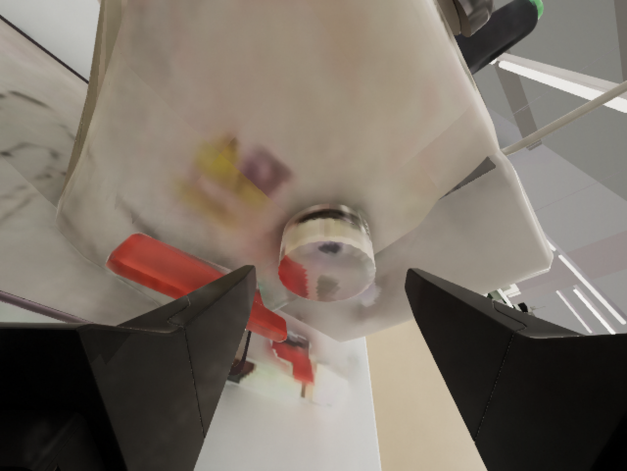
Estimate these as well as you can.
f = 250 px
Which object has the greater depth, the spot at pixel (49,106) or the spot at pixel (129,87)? the spot at pixel (49,106)
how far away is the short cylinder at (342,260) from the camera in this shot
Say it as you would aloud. four inches
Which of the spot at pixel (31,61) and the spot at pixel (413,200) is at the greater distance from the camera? the spot at pixel (31,61)
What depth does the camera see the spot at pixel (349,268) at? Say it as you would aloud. four inches
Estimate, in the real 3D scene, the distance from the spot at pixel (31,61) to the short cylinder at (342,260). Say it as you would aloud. eleven inches
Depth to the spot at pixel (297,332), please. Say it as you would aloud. ten inches
